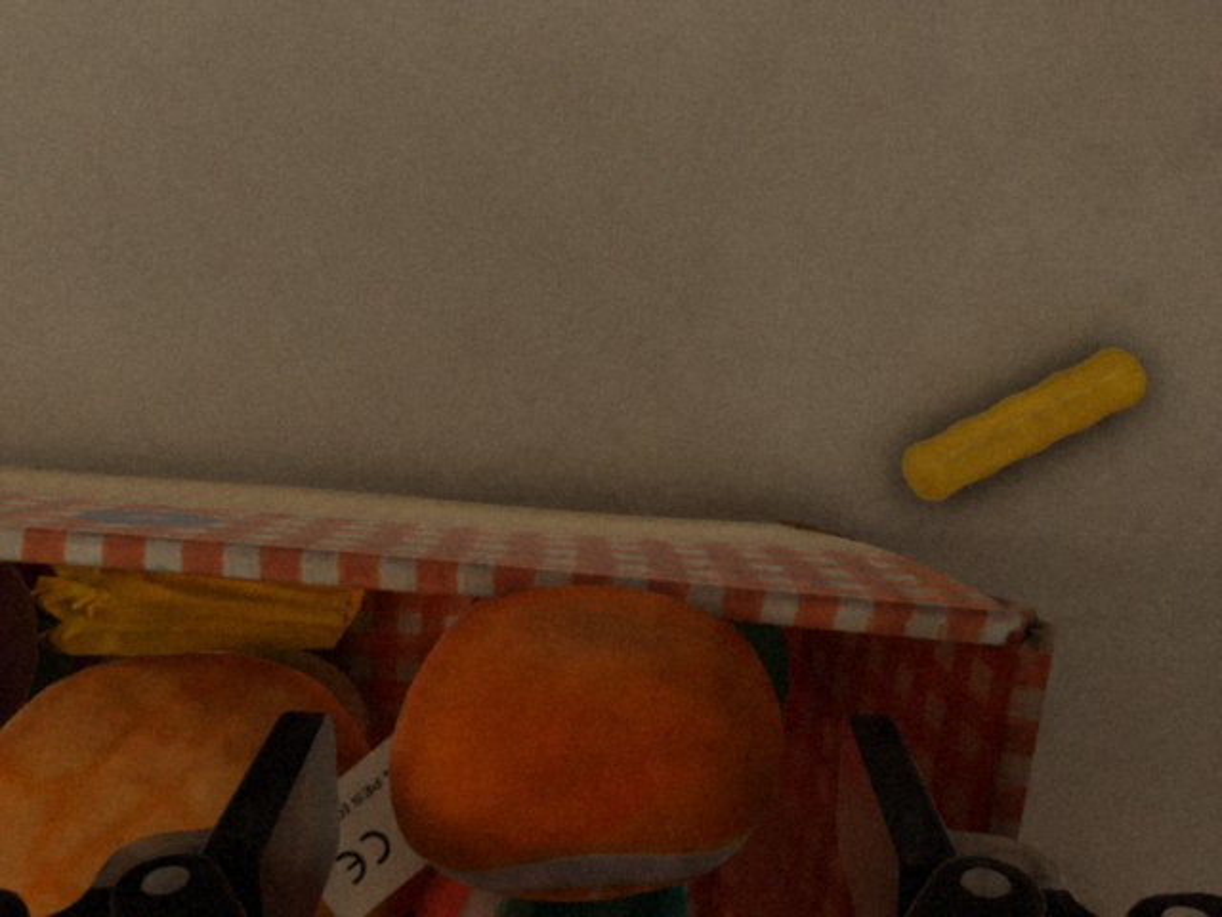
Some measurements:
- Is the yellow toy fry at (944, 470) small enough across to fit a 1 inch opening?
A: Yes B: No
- A
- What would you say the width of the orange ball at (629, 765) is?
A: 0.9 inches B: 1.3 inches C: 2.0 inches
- C
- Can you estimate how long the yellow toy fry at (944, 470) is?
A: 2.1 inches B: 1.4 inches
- A
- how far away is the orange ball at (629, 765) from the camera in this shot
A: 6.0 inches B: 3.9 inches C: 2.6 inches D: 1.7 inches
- A
